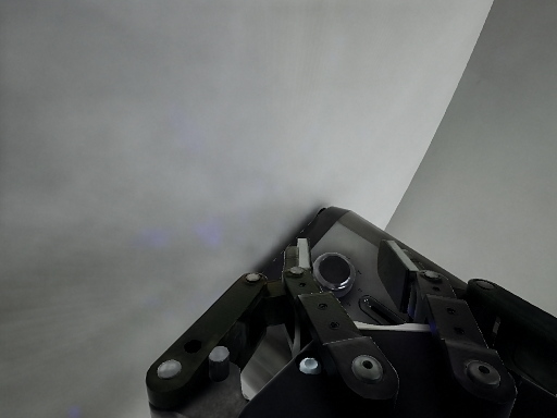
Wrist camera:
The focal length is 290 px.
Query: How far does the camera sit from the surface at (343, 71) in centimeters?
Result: 16.6
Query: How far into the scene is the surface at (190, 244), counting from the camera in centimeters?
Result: 13.5
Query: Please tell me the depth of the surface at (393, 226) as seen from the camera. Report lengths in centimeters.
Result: 69.6
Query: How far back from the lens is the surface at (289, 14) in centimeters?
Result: 11.3
